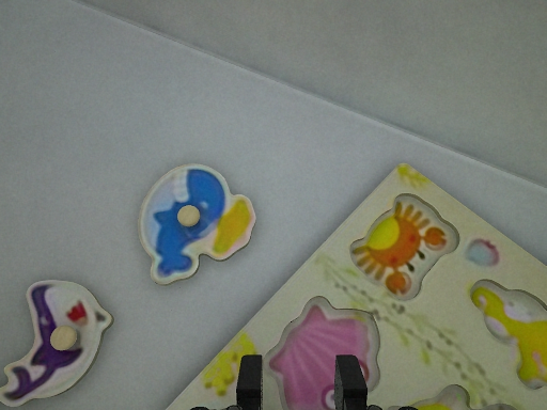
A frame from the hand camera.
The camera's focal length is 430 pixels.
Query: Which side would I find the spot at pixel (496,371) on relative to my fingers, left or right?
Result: right
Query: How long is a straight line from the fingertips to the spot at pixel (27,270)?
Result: about 17.8 cm
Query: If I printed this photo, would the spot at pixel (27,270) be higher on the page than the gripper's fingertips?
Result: yes
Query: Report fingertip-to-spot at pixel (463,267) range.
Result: about 13.5 cm
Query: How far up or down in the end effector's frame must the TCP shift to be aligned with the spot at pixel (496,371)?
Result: down 4.3 cm
